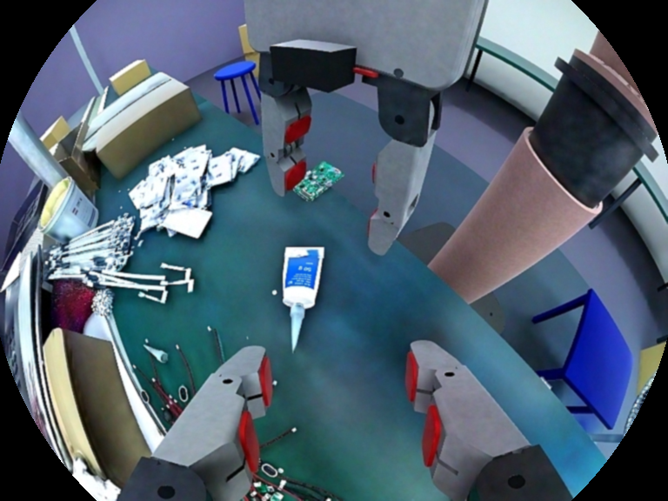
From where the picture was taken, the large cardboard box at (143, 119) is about 32.8 centimeters away.
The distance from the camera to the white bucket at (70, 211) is 23.4 centimeters.
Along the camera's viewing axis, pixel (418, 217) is 117.7 centimeters out.
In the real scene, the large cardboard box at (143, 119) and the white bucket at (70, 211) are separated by 23.8 centimeters, point to point.
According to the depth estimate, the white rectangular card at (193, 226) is 28.8 centimeters from the camera.
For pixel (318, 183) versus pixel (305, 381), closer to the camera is pixel (305, 381).
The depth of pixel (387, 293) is 25.9 centimeters.
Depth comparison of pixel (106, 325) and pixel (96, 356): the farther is pixel (106, 325).
